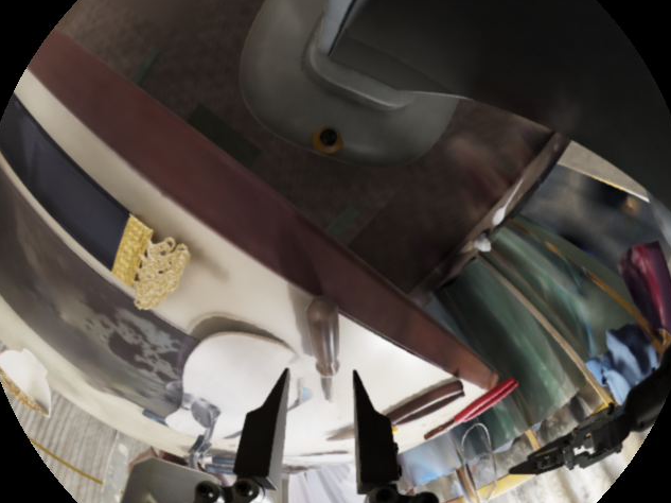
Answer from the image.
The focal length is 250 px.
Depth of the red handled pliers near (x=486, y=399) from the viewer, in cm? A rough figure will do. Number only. 25
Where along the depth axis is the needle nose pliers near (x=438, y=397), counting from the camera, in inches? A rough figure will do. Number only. 8
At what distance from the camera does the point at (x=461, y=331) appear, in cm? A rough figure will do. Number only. 48
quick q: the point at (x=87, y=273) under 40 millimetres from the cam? No
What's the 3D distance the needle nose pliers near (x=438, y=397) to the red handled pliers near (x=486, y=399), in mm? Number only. 126
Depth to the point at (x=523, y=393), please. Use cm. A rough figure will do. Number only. 30
